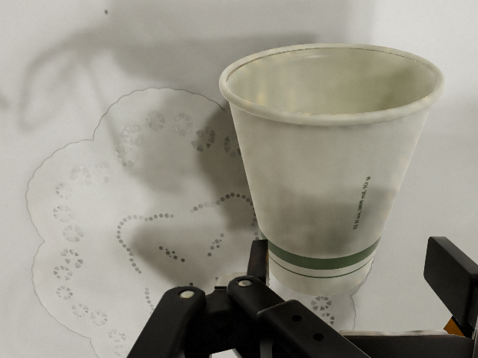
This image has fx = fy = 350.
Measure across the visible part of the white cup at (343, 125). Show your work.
Real size: about 10.6 cm
Edges: (321, 43), (377, 246)
Apparent size = sqrt((377 - 321)^2 + (246 - 43)^2) = 211 px
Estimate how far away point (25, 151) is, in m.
0.230
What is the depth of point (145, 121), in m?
0.221
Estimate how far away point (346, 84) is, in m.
0.183
